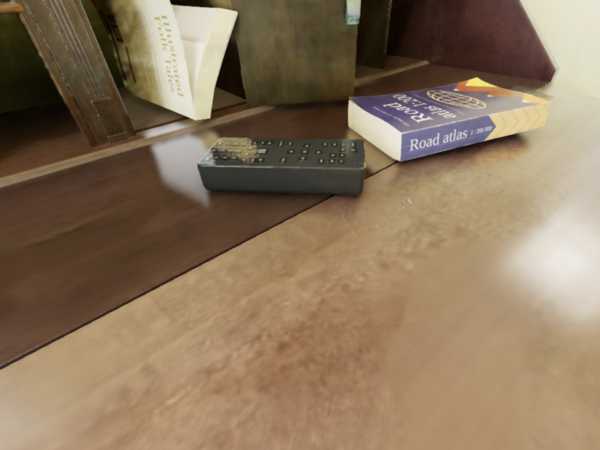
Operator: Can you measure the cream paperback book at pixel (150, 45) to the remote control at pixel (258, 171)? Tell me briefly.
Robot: Roughly 266 mm in a straight line.
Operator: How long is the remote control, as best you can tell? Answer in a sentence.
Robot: It measures roughly 135 mm.
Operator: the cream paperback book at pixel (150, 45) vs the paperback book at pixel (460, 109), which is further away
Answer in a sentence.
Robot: The cream paperback book is more distant.
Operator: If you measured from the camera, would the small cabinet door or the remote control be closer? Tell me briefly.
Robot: the remote control
